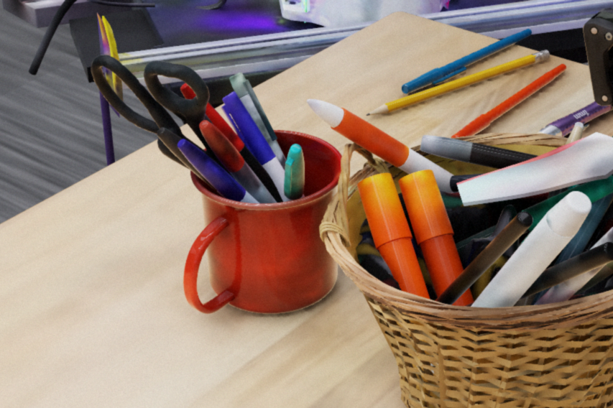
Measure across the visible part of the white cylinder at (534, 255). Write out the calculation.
True span ≈ 1.5 cm
Edges: (521, 244), (547, 266)
Span in pixels = √((547 - 521)² + (266 - 244)²) = 34 px
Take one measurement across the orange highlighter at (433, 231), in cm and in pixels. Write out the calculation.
True span ≈ 1.9 cm
Edges: (415, 238), (451, 226)
Span in pixels = √((451 - 415)² + (238 - 226)²) = 38 px
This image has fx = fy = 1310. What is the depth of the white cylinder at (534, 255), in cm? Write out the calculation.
Depth = focal length · true span / span in pixels = 1310 · 1.5 / 34 = 57.8 cm
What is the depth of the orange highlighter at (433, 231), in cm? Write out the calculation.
Depth = focal length · true span / span in pixels = 1310 · 1.9 / 38 = 65.5 cm
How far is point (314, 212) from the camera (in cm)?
75.6
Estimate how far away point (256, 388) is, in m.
0.733
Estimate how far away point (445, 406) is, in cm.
66.7
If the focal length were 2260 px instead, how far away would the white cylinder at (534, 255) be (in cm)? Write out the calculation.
Depth = focal length · true span / span in pixels = 2260 · 1.5 / 34 = 99.7 cm
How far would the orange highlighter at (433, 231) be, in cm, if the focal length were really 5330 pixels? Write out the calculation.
Depth = focal length · true span / span in pixels = 5330 · 1.9 / 38 = 266.5 cm
